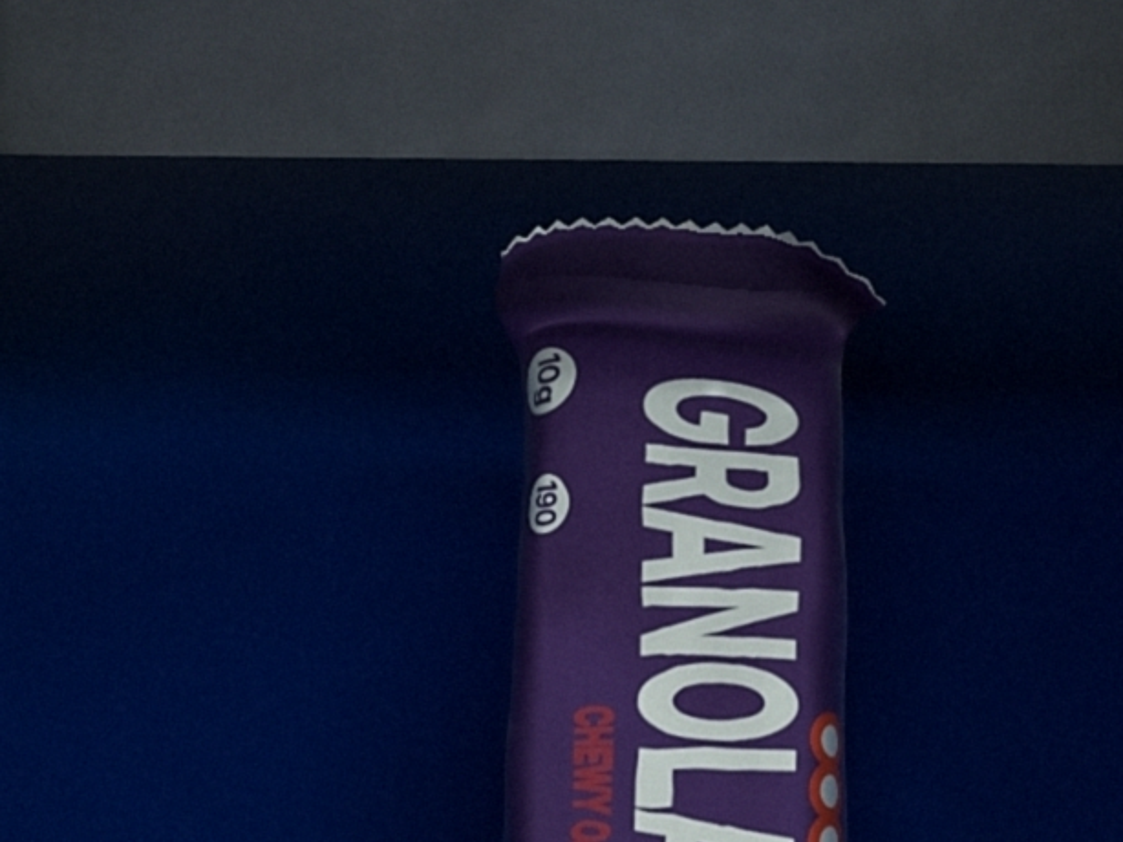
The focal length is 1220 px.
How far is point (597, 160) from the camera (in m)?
0.368
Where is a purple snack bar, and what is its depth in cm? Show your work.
Position in the image: (690, 474)
Endpoints: (510, 691), (844, 691)
Size in pixels = 844 - 510 = 334 px
Actual size ≈ 3.6 cm
Distance = focal length · actual size / size in pixels = 1220 · 3.6 / 334 = 13.1 cm
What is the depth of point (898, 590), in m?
0.227
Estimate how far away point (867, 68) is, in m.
0.346
